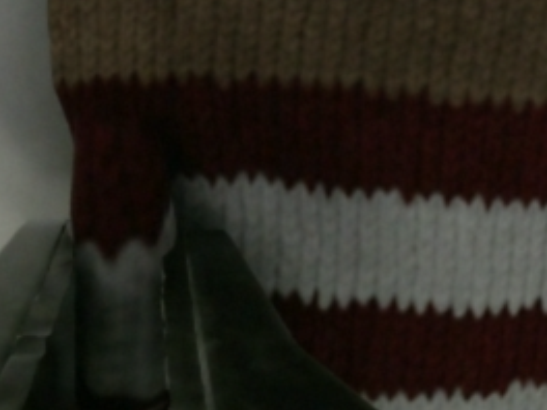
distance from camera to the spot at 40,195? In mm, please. 159
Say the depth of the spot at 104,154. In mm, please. 138
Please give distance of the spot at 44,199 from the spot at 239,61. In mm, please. 34
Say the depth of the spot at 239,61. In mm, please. 136
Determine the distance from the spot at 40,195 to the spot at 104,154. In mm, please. 23
